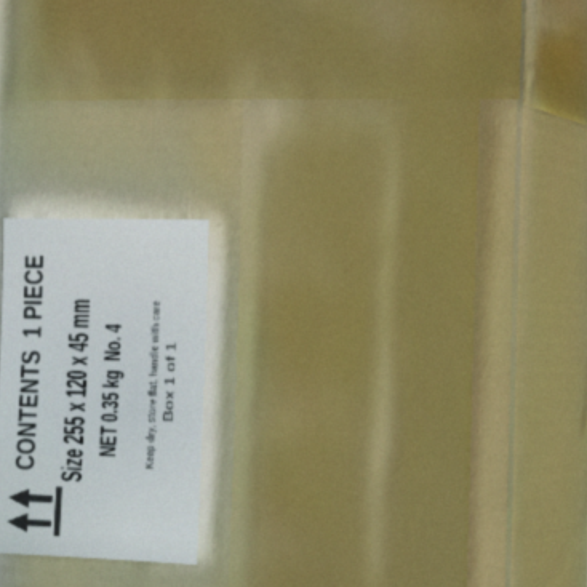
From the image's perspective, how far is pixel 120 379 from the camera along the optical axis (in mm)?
316

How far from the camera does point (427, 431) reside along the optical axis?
30.4cm

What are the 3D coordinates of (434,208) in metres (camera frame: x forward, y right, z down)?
(0.304, 0.030, -0.018)

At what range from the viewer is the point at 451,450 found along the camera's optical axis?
303 mm

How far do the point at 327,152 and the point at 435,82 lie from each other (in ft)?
0.091

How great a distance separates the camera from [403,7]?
30.6cm

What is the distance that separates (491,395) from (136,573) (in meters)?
0.087

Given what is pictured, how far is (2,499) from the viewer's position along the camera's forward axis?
1.052 feet

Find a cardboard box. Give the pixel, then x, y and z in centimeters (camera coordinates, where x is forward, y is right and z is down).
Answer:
(367, 565), at (30.5, 1.6, 5.8)

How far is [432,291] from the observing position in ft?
0.998

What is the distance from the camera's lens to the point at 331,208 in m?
0.308

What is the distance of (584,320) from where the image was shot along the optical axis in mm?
329

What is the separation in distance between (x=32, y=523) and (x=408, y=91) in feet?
0.417

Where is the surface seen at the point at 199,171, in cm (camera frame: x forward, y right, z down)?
(31.4, -2.1, -2.7)

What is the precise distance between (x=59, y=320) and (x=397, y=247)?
0.256 ft

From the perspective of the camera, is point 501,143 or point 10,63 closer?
point 501,143
